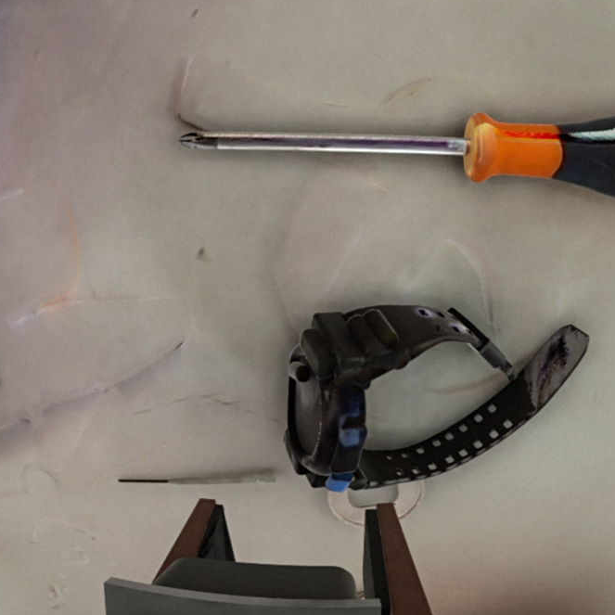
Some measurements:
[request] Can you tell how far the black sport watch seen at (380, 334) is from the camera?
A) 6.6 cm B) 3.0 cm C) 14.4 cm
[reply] C) 14.4 cm
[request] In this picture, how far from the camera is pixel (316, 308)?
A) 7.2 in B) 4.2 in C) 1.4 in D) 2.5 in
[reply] A) 7.2 in
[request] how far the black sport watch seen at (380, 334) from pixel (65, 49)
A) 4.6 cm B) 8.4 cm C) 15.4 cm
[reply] C) 15.4 cm
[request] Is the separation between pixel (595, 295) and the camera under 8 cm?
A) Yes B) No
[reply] B) No
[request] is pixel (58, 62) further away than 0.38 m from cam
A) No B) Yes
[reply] A) No
